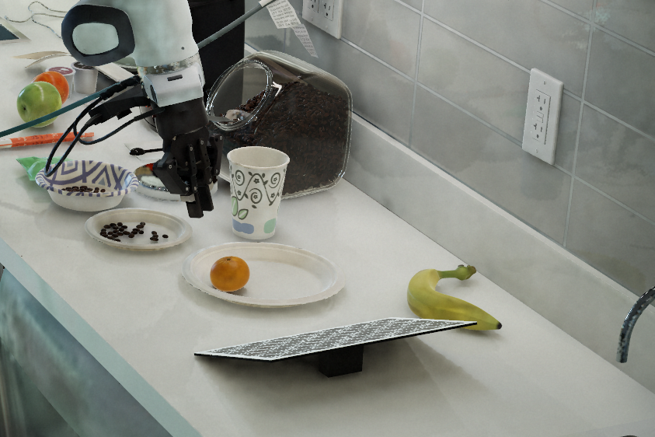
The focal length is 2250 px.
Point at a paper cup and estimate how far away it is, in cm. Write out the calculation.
Pixel: (252, 195)
Endpoints: (258, 146), (258, 239)
Size in the image = 239 − 146 = 93 px
Actual size ≈ 13.7 cm
Depth = focal length × actual size / size in the image = 2250 × 13.7 / 93 = 331.5 cm
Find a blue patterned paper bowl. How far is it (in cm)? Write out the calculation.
Pixel: (117, 182)
Endpoints: (39, 185), (138, 185)
Size in the image = 138 − 39 = 99 px
Actual size ≈ 14.6 cm
Depth = focal length × actual size / size in the image = 2250 × 14.6 / 99 = 331.8 cm
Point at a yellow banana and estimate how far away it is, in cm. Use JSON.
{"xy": [418, 284], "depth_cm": 303.7}
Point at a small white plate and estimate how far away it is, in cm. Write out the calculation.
Pixel: (127, 215)
Endpoints: (84, 229), (192, 229)
Size in the image = 192 − 84 = 108 px
Actual size ≈ 15.4 cm
Depth = focal length × actual size / size in the image = 2250 × 15.4 / 108 = 320.8 cm
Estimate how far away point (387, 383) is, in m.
2.82
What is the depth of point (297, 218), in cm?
331.6
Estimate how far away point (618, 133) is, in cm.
285.7
